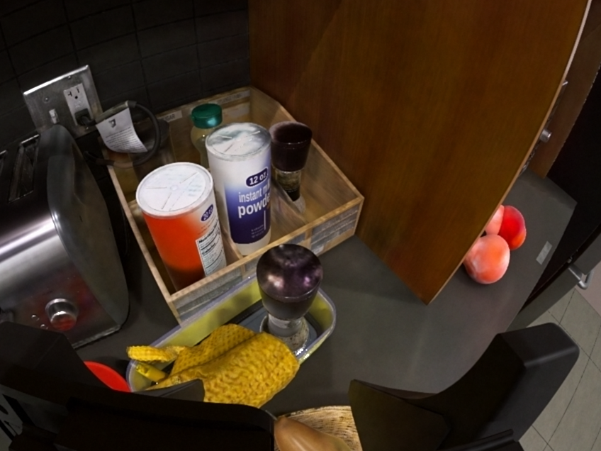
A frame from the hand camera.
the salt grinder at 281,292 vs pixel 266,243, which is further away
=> Pixel 266,243.
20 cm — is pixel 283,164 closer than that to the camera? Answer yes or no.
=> No.
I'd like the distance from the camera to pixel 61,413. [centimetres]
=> 3.2 cm.
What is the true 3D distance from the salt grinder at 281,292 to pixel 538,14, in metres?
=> 0.316 m.
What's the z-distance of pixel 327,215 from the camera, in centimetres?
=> 42.4 cm.
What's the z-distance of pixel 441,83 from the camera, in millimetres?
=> 276 mm.
